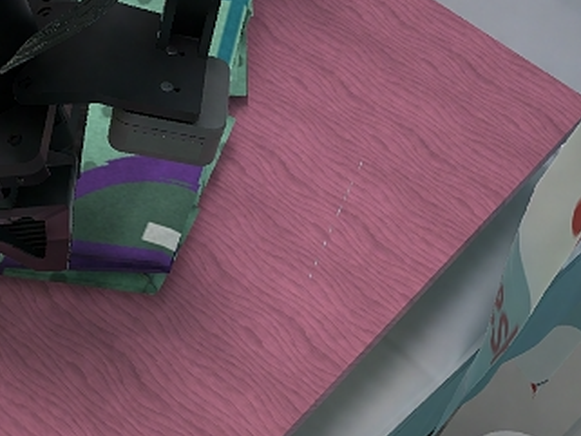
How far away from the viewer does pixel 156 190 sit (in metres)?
0.55

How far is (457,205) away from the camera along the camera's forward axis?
609 millimetres

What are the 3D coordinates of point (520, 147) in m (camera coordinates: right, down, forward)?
(0.143, -0.044, 0.647)

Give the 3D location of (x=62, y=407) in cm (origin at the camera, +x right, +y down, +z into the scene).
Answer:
(-11.0, 9.2, 48.4)

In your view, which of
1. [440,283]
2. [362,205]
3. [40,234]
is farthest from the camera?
[440,283]

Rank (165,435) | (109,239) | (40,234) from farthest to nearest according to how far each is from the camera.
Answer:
(109,239) > (165,435) > (40,234)

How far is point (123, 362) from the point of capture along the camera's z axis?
50.5 cm

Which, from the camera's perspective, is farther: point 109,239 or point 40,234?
point 109,239

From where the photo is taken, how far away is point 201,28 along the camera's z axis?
1.305 feet

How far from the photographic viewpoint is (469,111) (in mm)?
658

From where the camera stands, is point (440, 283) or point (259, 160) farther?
point (440, 283)

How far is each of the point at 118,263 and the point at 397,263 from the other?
0.16m

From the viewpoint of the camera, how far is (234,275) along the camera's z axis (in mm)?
549

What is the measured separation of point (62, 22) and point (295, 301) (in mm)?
271

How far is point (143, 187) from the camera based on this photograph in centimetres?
54.8

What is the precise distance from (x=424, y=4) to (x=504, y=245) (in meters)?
0.17

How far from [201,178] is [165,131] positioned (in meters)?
0.18

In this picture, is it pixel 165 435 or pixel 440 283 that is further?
pixel 440 283

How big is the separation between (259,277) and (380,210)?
0.09 meters

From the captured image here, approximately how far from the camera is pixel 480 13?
854 millimetres

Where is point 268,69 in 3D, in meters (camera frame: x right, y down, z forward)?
(-0.014, -0.094, 0.647)

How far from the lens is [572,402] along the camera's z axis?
1.53 m

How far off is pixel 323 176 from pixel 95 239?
14.8 cm
